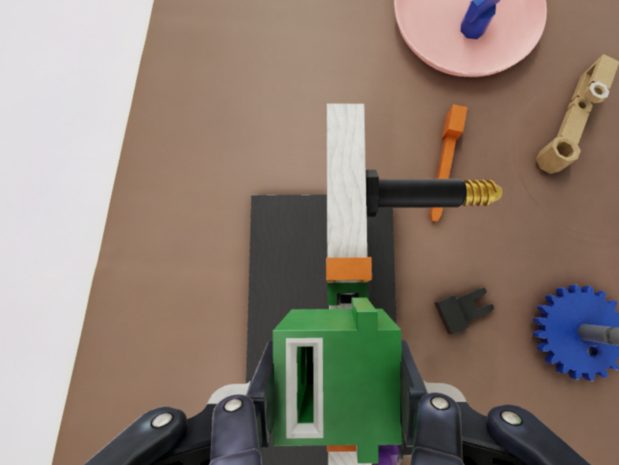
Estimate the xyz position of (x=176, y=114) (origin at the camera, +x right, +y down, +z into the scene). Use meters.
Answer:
(-0.171, -0.151, 0.440)

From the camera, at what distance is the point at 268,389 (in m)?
0.106

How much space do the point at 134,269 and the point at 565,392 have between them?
53.8 centimetres

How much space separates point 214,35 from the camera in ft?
1.510

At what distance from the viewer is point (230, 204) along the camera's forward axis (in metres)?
0.407

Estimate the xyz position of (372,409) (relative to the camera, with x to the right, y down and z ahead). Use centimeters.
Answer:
(2.4, 6.8, 11.1)

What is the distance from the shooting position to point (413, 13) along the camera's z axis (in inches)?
17.27

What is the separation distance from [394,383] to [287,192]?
0.317 m

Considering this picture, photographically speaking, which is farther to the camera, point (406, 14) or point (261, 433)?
point (406, 14)

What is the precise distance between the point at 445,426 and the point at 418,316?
299 millimetres

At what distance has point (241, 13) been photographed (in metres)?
0.464

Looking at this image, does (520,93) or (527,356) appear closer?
(527,356)

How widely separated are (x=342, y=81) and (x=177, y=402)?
1.479 ft

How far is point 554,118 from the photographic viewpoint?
394 millimetres

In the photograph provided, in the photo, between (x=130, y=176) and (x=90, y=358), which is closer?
(x=90, y=358)

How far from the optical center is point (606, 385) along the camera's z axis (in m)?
0.319

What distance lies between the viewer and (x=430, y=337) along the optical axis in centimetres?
34.9

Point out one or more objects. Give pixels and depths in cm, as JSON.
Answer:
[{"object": "wedge", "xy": [452, 121], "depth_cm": 37.7}, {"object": "block", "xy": [319, 357], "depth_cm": 11.4}, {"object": "blue gear wheel", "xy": [564, 316], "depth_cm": 31.8}]
